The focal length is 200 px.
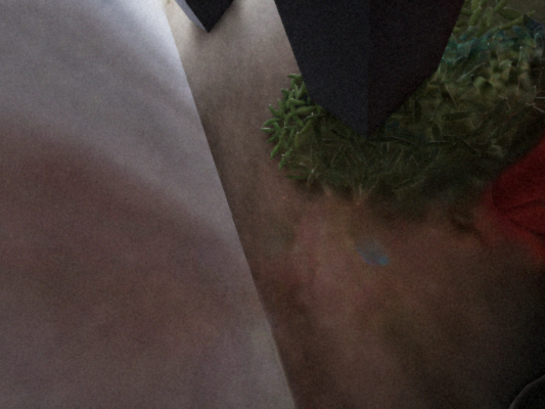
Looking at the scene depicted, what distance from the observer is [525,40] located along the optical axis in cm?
26.7

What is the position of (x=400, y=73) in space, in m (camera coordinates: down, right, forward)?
(-0.161, 0.162, 0.242)

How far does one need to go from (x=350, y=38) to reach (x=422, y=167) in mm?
222

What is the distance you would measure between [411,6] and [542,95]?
0.857 ft

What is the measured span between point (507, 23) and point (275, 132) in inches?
15.38

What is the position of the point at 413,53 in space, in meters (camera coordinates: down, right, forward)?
(-0.175, 0.169, 0.229)

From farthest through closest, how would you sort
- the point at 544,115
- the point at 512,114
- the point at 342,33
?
1. the point at 512,114
2. the point at 544,115
3. the point at 342,33

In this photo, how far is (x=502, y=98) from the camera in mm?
273

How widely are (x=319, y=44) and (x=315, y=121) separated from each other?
16.6 centimetres

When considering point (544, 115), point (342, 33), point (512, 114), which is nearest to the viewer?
point (342, 33)

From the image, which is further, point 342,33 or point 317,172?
point 317,172

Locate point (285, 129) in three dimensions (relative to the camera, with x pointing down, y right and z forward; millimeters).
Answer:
(-158, 36, 423)

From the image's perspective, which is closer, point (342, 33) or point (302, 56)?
point (342, 33)

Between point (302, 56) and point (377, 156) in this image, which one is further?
point (377, 156)

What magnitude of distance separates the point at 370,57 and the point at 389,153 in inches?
7.18

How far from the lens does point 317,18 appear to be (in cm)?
20.1

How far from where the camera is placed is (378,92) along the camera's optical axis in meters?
0.244

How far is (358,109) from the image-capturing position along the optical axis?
10.89 inches

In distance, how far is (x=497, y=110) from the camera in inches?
10.69

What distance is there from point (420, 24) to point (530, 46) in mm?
232

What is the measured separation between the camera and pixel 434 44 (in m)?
0.242

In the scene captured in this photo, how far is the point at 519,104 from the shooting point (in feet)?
0.873

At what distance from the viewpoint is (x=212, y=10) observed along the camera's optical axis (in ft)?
1.944
